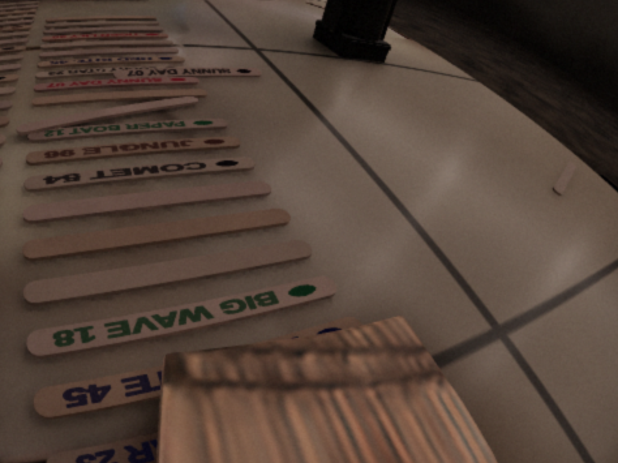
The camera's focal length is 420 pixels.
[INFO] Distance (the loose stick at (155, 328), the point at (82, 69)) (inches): 8.3
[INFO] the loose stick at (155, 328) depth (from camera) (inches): 4.9
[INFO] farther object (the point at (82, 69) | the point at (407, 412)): point at (82, 69)
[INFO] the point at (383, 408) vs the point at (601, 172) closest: point at (383, 408)
